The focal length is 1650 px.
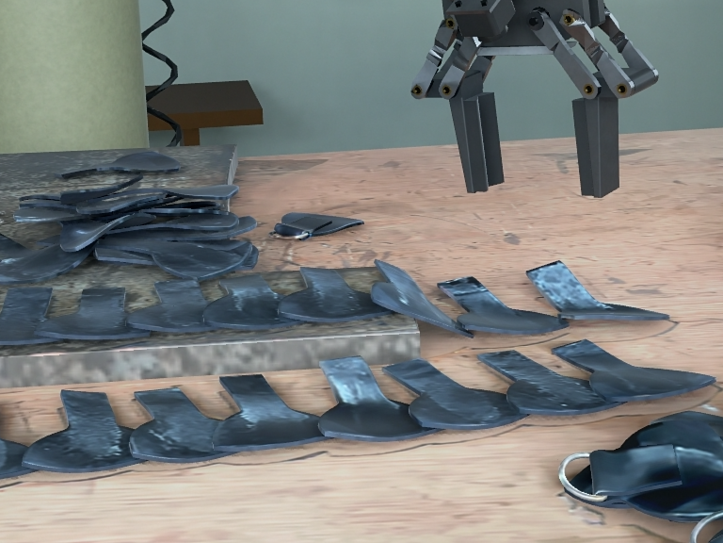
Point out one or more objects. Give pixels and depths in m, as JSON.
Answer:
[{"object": "flat blank", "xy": [14, 318], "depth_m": 0.754}, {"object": "leather fob", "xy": [319, 225], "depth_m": 0.958}]

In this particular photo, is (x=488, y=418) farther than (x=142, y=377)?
No

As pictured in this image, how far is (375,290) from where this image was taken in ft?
2.459

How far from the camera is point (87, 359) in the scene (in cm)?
71.7

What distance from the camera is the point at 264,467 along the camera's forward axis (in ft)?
2.040

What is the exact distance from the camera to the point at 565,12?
873 millimetres

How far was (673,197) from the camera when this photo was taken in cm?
101.7

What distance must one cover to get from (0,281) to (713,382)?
35.4 cm

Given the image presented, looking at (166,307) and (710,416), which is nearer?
(710,416)

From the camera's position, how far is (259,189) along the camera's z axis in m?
1.076

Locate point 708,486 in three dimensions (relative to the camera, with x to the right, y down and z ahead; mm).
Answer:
(118, 73, 560)

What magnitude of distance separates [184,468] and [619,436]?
16.8cm

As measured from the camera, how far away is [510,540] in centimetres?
55.2

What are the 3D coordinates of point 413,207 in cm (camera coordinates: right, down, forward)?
(3.2, -3.9, 101.4)

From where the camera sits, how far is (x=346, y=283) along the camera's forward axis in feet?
2.590

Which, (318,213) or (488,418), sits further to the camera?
(318,213)

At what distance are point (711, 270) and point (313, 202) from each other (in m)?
0.281

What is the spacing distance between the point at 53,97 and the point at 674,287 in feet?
2.299
